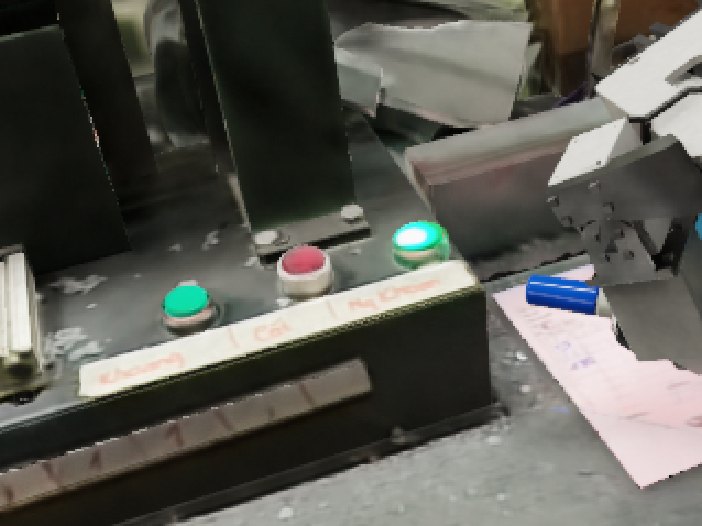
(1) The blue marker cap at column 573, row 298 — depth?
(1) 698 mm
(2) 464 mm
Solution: 2
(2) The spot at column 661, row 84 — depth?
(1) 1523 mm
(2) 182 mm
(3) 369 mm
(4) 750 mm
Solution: 3
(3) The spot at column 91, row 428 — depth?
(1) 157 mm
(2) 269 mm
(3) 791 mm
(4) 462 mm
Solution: 4
